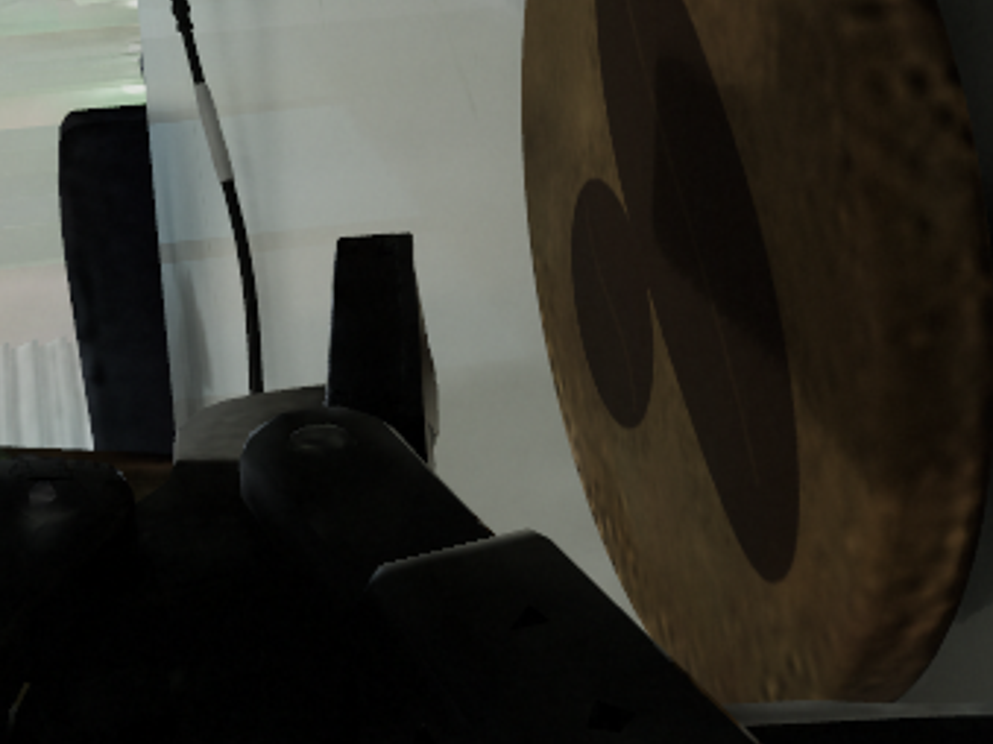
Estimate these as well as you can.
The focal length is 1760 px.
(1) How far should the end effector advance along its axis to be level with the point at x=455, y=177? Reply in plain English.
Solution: Depth-wise, along the approach, the point at x=455, y=177 lies in front of the fingers by 138mm.
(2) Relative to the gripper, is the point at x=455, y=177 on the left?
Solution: Yes
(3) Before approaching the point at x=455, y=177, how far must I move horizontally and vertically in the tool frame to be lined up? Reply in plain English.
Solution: In the tool frame, pointing the fingers straight at the point at x=455, y=177 calls for a shift of 13mm to the left and 39mm down.
